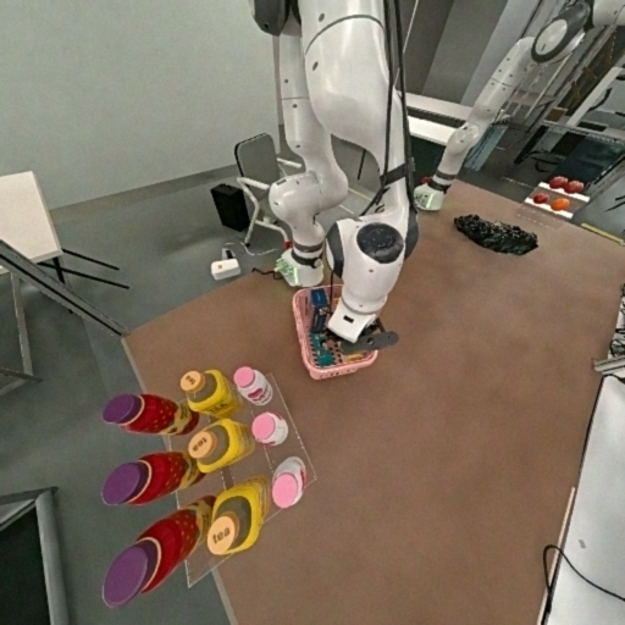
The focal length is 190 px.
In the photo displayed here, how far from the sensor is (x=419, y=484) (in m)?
0.489

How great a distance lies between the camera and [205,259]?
193.1cm

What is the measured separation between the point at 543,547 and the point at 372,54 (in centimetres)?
98.9

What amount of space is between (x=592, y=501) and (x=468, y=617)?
43.5 centimetres

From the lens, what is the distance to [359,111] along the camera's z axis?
0.893 ft

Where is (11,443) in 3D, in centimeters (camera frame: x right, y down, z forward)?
(-163.9, 71.5, 105.1)

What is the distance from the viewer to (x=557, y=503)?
48.2cm

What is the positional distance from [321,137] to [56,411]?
6.429ft

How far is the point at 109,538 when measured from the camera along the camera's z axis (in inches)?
34.61

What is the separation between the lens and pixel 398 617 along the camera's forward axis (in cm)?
37.5

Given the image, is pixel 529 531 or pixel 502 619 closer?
pixel 502 619

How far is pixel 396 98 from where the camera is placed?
0.910ft

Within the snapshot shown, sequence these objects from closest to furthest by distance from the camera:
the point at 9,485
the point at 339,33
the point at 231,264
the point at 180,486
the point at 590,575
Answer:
1. the point at 339,33
2. the point at 180,486
3. the point at 590,575
4. the point at 9,485
5. the point at 231,264

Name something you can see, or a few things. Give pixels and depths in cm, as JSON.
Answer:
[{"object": "red bottle", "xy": [123, 413], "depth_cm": 25.3}, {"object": "pink basket", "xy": [300, 307], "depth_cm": 67.2}, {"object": "yellow bottle", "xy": [242, 513], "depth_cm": 25.0}, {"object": "black bag", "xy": [510, 243], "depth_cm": 101.2}]

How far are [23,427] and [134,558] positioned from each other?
1.771 meters

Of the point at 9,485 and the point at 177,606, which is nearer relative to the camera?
the point at 177,606

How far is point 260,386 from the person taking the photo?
0.426 meters

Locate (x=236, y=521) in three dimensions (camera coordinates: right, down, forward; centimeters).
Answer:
(-9.1, 25.0, 23.0)
